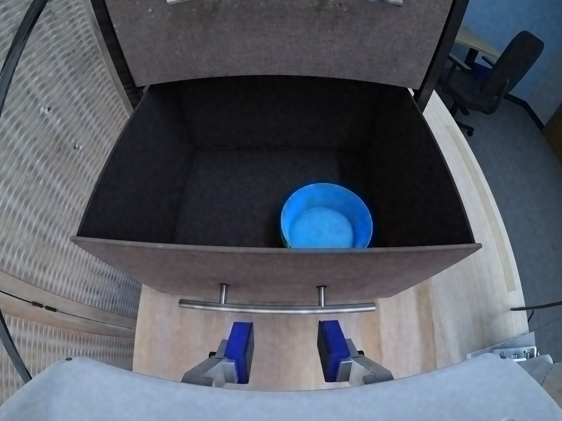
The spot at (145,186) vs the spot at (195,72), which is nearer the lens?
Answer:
the spot at (195,72)
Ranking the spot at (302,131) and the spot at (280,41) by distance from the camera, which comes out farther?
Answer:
the spot at (302,131)
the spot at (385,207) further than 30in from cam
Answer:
no
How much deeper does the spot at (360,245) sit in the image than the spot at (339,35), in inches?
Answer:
approx. 4.3in
